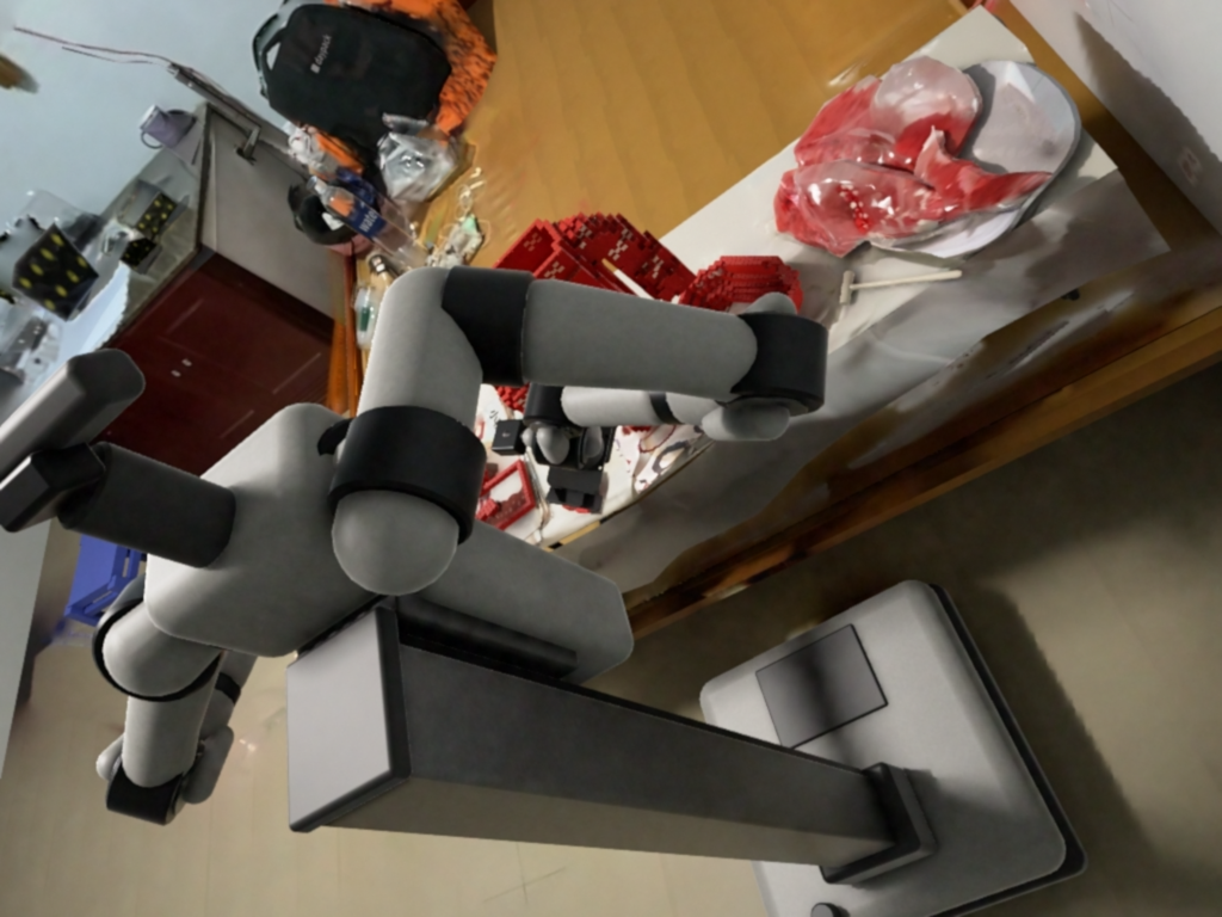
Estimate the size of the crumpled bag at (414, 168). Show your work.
True span ≈ 18.7 cm
Edge pixels: (383, 164), (449, 174)
Apparent span = √((449 - 383)² + (174 - 164)²) = 67 px
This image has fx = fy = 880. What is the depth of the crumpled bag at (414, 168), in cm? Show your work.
Depth = focal length · true span / apparent span = 880 · 18.7 / 67 = 245.6 cm
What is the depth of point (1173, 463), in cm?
147.6
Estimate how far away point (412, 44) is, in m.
2.509
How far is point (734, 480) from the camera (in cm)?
123.6
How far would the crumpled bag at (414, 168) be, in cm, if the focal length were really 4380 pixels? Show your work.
Depth = focal length · true span / apparent span = 4380 · 18.7 / 67 = 1222.5 cm
